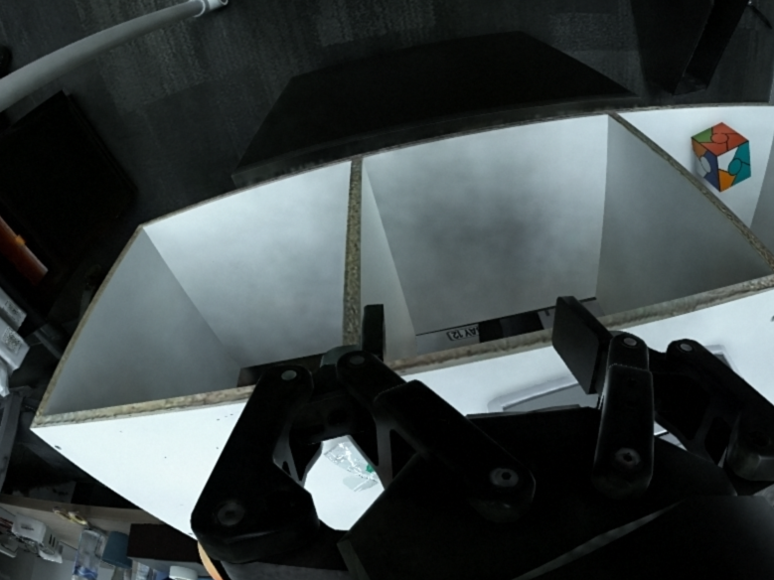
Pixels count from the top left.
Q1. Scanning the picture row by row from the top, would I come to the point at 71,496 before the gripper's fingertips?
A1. No.

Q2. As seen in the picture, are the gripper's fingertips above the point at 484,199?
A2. No.

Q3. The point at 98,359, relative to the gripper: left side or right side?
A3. Left.

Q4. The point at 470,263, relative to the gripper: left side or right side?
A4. Right.

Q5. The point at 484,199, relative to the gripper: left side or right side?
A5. Right.

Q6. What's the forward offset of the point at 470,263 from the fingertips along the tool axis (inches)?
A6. 15.1 in.

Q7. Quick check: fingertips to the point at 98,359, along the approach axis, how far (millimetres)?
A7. 176 mm.

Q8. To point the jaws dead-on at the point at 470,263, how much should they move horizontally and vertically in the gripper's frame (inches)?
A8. 3.2 in to the right, then 4.3 in down.

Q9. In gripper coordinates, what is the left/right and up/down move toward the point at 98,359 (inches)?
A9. 13.1 in to the left, then 5.1 in down.

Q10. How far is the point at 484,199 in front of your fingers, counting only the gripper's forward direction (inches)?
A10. 13.9 in.

